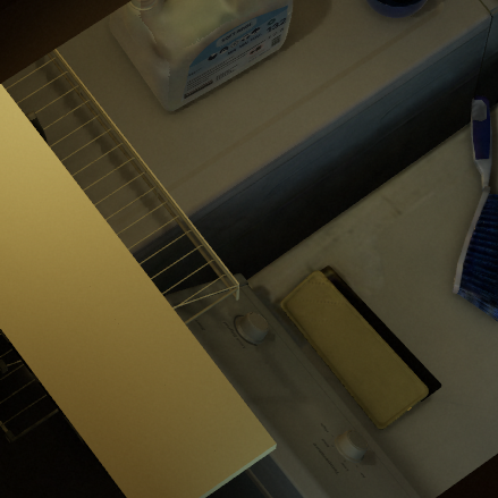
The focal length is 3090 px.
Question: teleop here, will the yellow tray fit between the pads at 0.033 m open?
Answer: no

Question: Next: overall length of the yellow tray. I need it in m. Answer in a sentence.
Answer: The overall length of the yellow tray works out to 0.2 m.

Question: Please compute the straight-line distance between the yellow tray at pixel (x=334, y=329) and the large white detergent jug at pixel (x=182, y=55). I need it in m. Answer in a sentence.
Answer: The actual distance between the yellow tray at pixel (x=334, y=329) and the large white detergent jug at pixel (x=182, y=55) is close to 0.4 m.

